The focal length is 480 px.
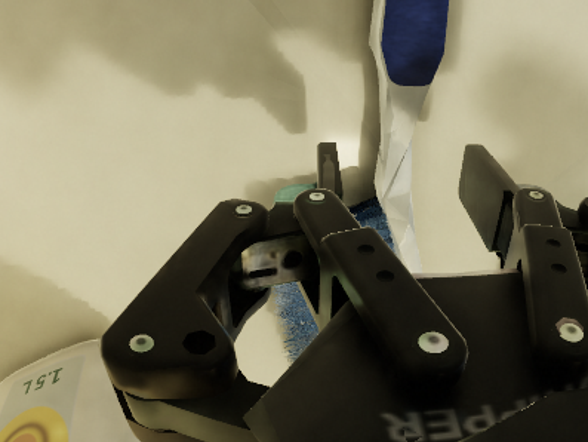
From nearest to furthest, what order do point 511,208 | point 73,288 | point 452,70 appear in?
1. point 511,208
2. point 452,70
3. point 73,288

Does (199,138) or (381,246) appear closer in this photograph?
(381,246)

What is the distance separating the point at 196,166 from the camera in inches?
7.49

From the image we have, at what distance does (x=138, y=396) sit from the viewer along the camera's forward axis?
8.0 centimetres

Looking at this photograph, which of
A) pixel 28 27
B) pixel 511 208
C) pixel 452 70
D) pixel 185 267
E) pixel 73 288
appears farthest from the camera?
pixel 73 288

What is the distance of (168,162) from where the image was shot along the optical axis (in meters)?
0.188

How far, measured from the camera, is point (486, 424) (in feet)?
0.217

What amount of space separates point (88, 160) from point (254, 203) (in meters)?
0.099

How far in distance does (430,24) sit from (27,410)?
0.804 feet

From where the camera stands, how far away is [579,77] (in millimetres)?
186

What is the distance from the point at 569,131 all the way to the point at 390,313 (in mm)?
174

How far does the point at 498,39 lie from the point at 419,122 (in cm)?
4.8

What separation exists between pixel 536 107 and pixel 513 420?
0.185 metres

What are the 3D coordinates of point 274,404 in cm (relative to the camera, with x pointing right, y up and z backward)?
(-0.3, -2.9, -7.3)

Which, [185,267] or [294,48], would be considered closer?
[185,267]

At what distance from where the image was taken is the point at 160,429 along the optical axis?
0.085 metres

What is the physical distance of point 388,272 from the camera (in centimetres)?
8.9

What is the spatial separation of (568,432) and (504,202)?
0.332 feet

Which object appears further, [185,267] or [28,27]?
[28,27]

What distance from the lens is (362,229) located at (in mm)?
102

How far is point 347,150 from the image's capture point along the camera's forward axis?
0.634 feet

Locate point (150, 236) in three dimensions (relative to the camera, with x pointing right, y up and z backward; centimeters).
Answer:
(-6.2, -0.8, -20.6)

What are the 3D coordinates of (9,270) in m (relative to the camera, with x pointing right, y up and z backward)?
(-0.139, -0.029, -0.210)
